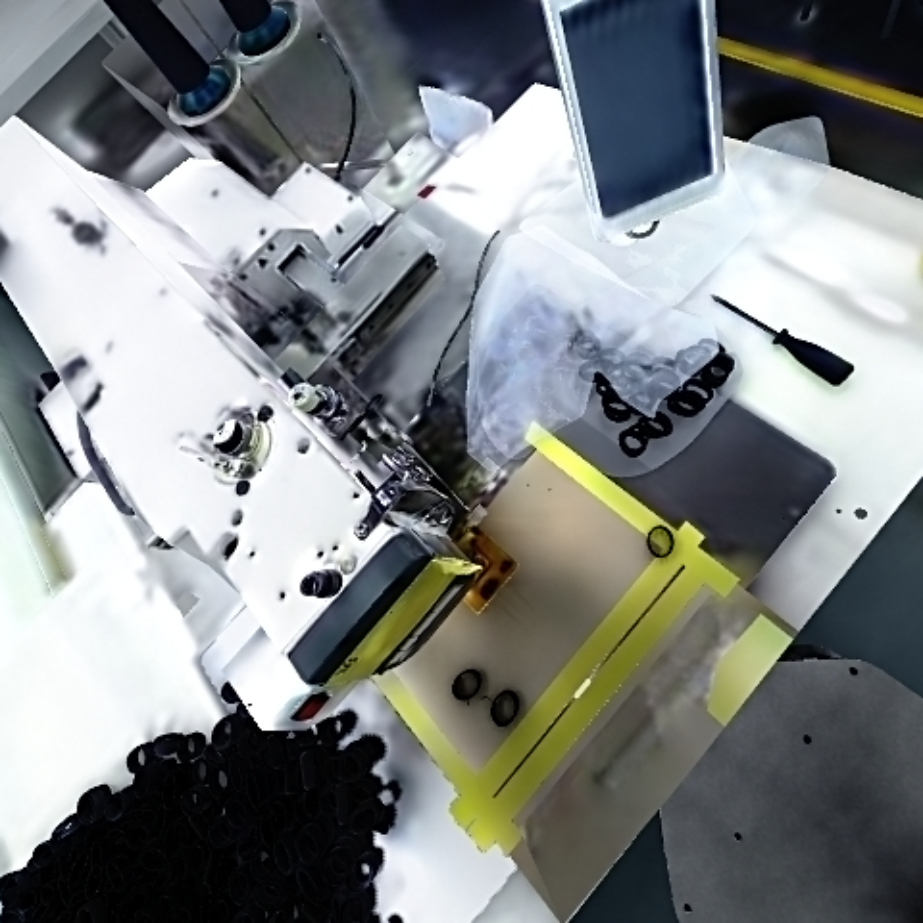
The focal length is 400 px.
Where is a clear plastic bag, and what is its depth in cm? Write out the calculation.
Pixel: (585, 324)
Opposite edges: (471, 321), (722, 332)
Span in pixels = sqrt((722 - 471)**2 + (332 - 321)**2) = 251 px
Physical span ~ 32.2 cm
Distance = focal length * physical span / span in pixels = 400 * 32.2 / 251 = 51.3 cm
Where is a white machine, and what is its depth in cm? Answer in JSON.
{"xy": [322, 533], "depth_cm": 28.1}
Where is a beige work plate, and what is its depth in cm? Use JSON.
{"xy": [593, 704], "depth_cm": 44.8}
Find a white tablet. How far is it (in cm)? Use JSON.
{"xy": [635, 49], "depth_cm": 38.6}
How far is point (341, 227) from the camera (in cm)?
68.0
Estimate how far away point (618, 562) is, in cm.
48.1
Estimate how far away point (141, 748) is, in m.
0.563
